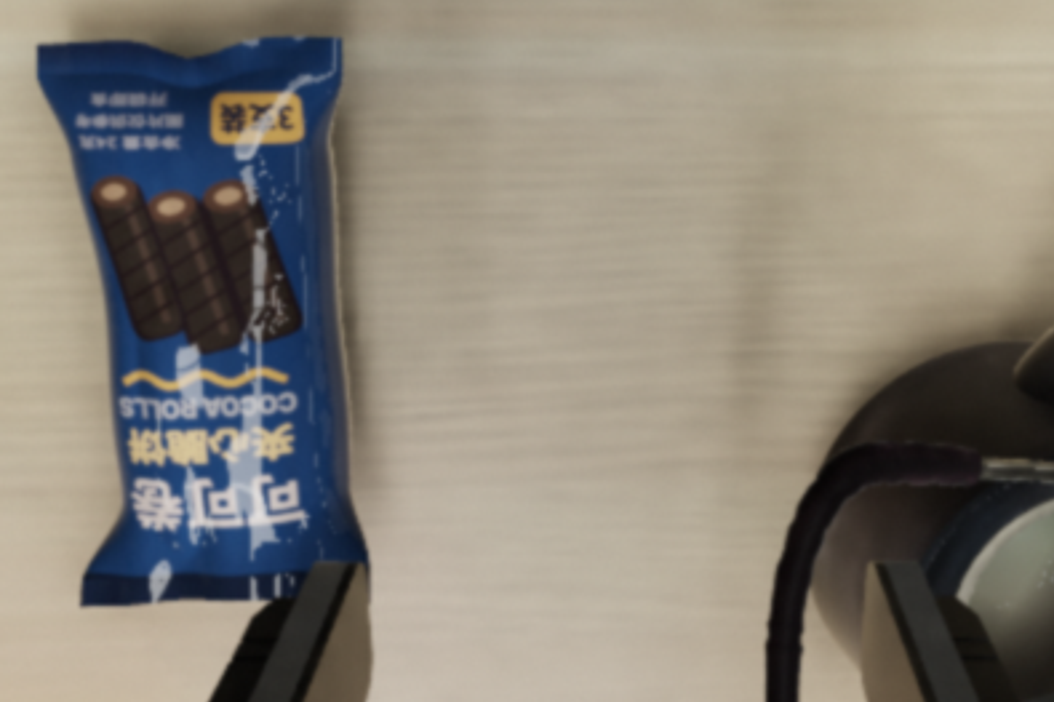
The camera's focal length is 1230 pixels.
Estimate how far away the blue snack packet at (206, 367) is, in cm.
25.1
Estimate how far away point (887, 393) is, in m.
0.286
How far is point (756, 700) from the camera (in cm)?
30.7
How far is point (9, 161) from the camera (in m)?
0.265
